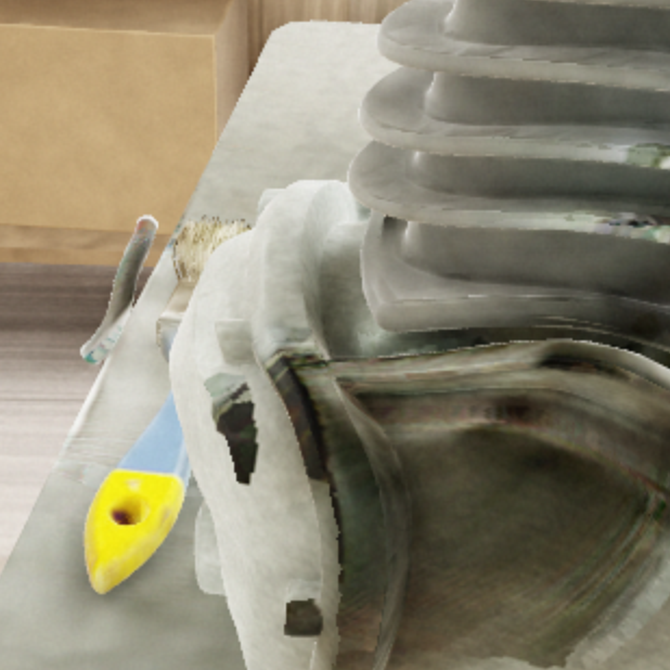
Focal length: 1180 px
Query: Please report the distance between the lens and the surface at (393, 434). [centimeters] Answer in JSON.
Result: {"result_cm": 18.9}
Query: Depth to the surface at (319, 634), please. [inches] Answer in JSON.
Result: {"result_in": 7.6}
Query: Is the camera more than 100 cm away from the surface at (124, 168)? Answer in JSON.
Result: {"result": true}
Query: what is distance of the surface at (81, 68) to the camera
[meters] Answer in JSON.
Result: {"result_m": 1.436}
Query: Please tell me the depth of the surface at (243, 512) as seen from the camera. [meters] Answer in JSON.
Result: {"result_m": 0.200}
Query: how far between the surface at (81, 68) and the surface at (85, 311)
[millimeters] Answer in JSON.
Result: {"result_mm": 456}
